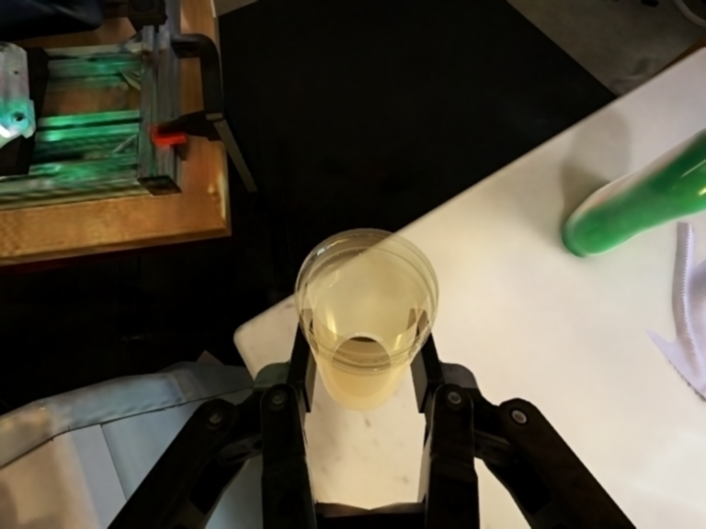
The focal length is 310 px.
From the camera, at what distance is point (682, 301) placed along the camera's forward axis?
315 millimetres

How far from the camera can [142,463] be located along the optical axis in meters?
0.233

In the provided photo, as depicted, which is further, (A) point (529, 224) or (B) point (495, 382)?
(A) point (529, 224)

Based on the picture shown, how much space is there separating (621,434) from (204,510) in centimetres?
35.0

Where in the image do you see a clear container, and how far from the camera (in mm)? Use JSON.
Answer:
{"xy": [344, 315], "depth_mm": 155}

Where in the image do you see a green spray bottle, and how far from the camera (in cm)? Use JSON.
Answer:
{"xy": [609, 219], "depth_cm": 28.4}

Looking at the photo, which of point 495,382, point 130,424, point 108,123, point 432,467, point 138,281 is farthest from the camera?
point 138,281

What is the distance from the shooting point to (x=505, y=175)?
13.94 inches

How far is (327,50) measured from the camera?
66.77 inches

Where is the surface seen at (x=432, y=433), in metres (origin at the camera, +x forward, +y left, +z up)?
(0.090, -0.023, -0.050)

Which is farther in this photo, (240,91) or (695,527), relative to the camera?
(240,91)

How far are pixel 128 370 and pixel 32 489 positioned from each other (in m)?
1.200

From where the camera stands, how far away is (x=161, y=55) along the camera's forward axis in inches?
18.28

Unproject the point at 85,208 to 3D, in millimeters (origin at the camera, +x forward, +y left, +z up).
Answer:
(427, 371, 77)

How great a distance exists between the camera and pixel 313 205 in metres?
1.391

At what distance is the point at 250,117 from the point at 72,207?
4.238 ft

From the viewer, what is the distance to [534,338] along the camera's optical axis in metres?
0.301

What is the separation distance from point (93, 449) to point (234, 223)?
48.72 inches

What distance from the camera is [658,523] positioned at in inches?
10.09
